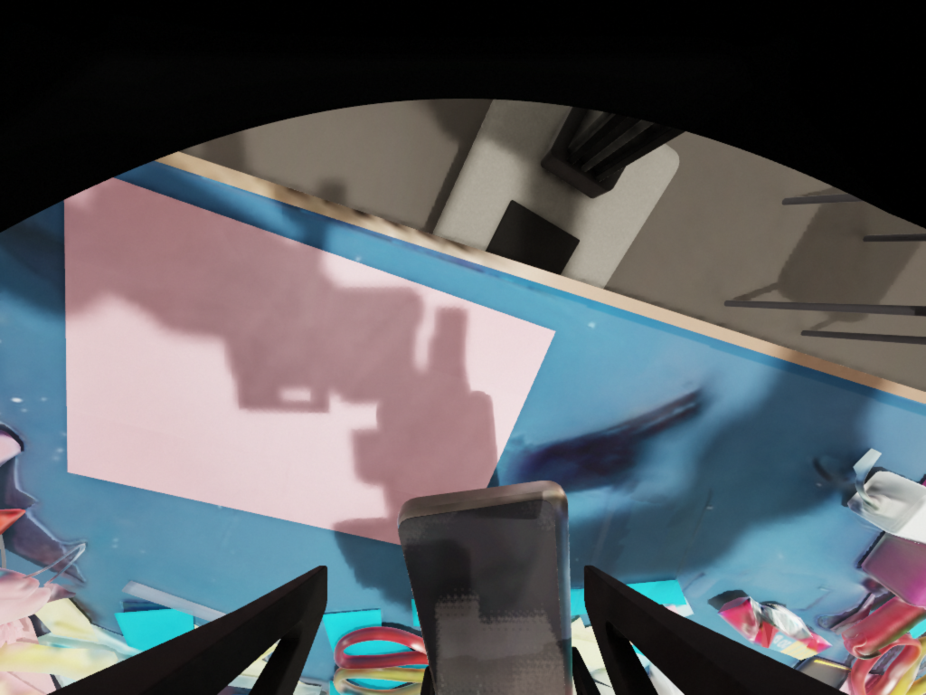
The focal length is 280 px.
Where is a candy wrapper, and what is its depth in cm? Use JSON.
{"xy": [776, 634], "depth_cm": 26.7}
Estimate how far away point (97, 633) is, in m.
0.25
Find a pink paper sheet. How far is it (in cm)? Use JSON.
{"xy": [282, 404], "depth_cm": 19.6}
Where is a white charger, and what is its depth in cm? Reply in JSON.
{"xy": [882, 493], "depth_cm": 23.2}
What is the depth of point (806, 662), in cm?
30.7
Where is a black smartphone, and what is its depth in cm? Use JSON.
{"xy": [464, 591], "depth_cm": 13.5}
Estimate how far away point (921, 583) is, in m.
0.24
